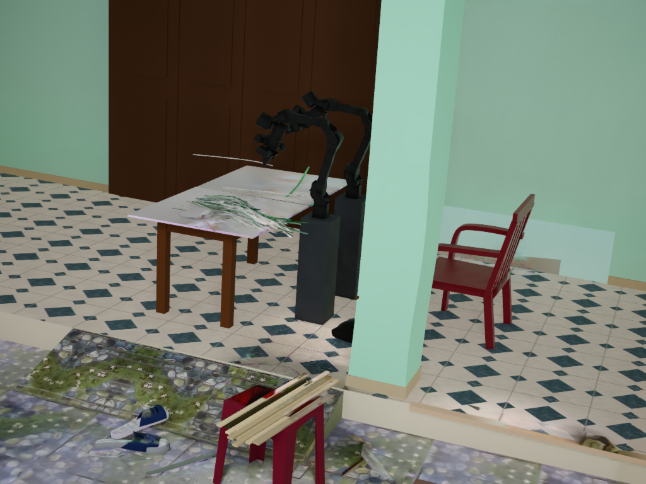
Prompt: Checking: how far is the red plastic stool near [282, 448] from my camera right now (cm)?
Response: Around 319cm.

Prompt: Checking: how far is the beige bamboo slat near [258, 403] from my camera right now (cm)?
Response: Around 329cm.

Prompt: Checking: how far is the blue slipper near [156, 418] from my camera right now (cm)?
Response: Around 376cm.

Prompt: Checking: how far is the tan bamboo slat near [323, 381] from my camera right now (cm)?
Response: Around 350cm.

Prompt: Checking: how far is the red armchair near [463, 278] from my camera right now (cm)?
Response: Around 459cm.

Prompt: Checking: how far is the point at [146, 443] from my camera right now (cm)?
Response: Around 359cm.

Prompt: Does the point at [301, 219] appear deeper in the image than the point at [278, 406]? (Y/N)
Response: Y.

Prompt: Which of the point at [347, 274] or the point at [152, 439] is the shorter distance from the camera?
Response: The point at [152, 439].

